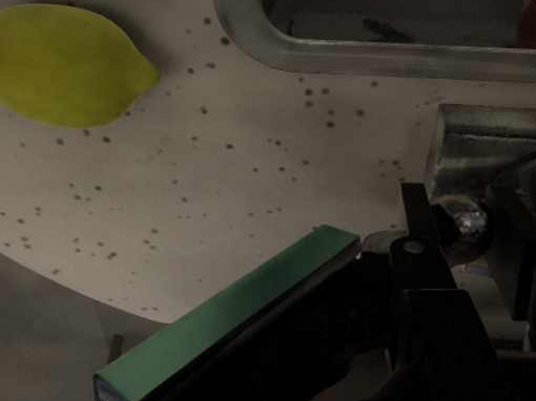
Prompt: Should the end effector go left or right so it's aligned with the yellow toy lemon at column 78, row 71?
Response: left

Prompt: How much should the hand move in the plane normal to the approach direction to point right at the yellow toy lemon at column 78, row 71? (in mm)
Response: 112 millimetres to the left, 36 millimetres up

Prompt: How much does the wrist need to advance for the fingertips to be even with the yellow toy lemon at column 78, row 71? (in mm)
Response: 18 millimetres

